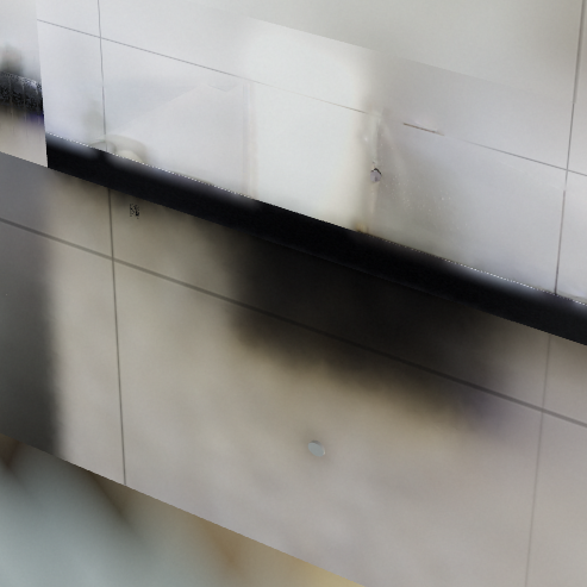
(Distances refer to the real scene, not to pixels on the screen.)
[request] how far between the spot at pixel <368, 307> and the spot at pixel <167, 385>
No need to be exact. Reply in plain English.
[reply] It's about 2 ft.
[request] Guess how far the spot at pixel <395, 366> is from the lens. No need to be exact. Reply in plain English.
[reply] Its depth is about 13 ft.
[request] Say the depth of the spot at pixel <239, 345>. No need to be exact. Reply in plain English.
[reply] Estimated at 14 ft.
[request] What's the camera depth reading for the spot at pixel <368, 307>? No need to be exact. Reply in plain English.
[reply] It's roughly 13 ft from the lens.
